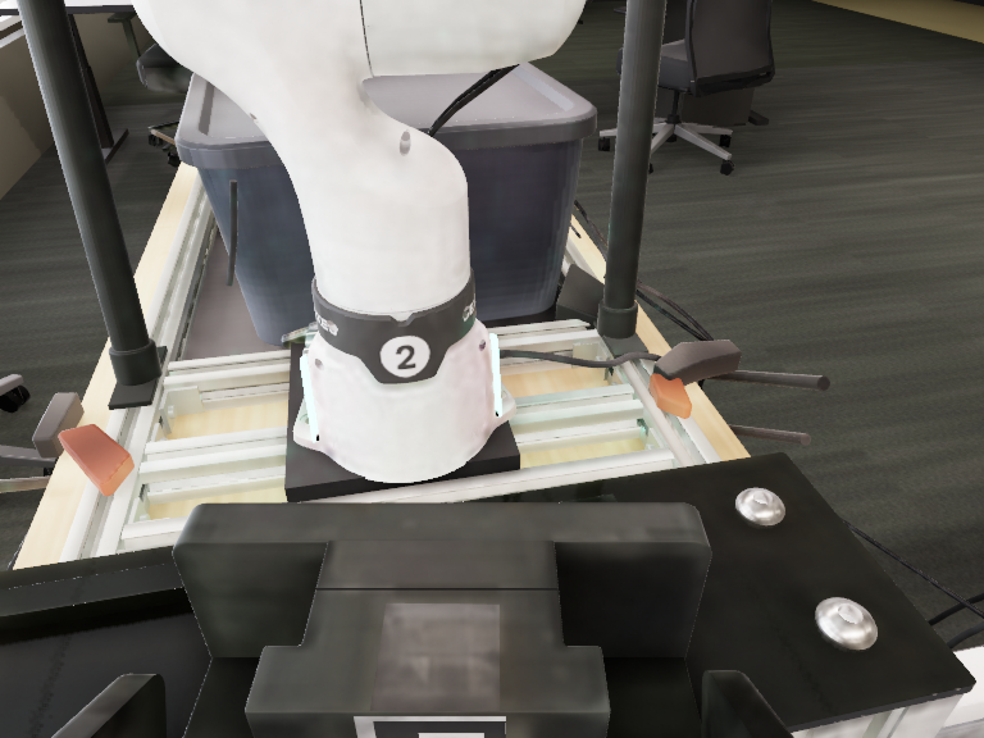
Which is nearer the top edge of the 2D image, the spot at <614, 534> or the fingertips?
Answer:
The spot at <614, 534> is nearer the top of the 2D image than the fingertips.
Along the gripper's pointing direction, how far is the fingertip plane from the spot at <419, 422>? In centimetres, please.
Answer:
39.4 centimetres or so.
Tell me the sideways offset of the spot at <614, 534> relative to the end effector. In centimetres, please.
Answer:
Maybe 3.2 centimetres to the right.
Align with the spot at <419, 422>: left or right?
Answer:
Looks like left.
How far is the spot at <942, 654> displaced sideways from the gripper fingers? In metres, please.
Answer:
That's 0.113 metres to the right.
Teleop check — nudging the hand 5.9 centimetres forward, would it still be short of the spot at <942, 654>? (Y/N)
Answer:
N
